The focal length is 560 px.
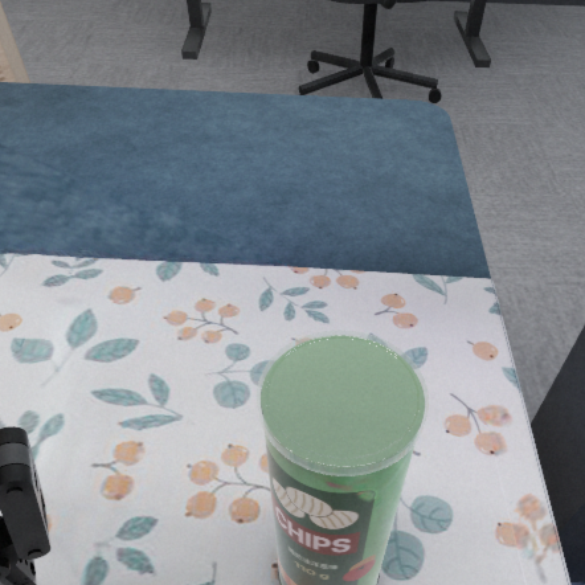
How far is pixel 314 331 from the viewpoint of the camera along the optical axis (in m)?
0.515

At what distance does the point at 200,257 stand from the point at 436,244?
9.85 inches

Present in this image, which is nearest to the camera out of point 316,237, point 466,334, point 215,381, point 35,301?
point 215,381

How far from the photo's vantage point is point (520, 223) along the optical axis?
191.3 cm

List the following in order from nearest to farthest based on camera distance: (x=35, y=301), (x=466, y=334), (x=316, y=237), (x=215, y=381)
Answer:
(x=215, y=381)
(x=466, y=334)
(x=35, y=301)
(x=316, y=237)

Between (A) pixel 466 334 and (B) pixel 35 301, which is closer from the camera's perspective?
(A) pixel 466 334

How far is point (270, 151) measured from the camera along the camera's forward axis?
29.59 inches

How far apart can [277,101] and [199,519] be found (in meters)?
0.639

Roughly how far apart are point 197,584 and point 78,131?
62.6 cm

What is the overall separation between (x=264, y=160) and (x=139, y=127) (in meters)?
0.183

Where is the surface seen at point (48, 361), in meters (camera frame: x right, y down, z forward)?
(-0.208, 0.062, 0.493)

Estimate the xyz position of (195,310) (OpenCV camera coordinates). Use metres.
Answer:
(-0.090, 0.019, 0.537)

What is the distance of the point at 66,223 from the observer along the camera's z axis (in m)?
0.641

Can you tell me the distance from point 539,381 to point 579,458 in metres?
0.928

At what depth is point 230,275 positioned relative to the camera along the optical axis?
57.3cm

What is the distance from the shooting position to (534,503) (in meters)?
0.382

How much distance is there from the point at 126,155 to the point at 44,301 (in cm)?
26.3

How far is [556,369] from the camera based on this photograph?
1431mm

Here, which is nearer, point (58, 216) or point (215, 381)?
point (215, 381)

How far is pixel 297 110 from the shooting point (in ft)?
2.735

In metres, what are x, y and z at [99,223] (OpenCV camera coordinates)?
(-0.206, -0.071, 0.641)

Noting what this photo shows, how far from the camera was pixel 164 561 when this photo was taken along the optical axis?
1.179ft
